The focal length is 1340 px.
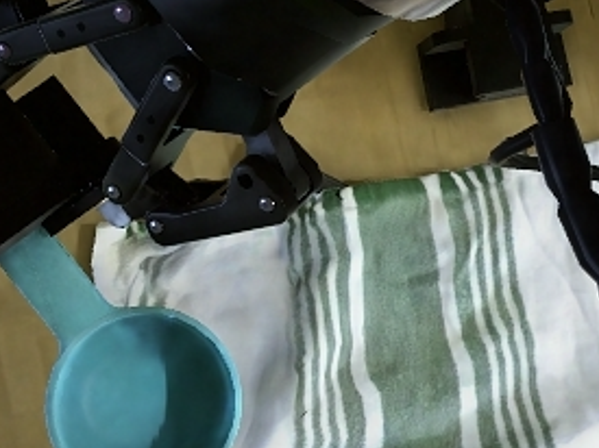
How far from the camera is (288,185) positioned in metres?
0.429

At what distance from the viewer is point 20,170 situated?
474mm

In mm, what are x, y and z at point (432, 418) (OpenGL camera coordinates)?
(86, -126, -861)

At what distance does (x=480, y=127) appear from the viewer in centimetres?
90.1

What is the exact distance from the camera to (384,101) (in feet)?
2.922

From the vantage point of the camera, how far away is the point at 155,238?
0.459 metres

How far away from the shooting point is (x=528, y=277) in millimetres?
893

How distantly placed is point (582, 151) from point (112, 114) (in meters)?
0.515

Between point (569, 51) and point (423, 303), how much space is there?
0.208 metres

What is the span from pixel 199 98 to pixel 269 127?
0.077 feet

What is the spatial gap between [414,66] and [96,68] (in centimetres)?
20.9

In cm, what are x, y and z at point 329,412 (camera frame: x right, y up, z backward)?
(1.9, -11.7, -83.4)

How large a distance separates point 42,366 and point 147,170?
412mm

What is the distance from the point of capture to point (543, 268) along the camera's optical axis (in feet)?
2.938

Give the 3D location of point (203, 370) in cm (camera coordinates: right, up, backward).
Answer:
(-3.7, -5.7, -52.3)

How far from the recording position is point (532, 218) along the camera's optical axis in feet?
2.923

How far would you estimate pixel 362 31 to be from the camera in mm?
381
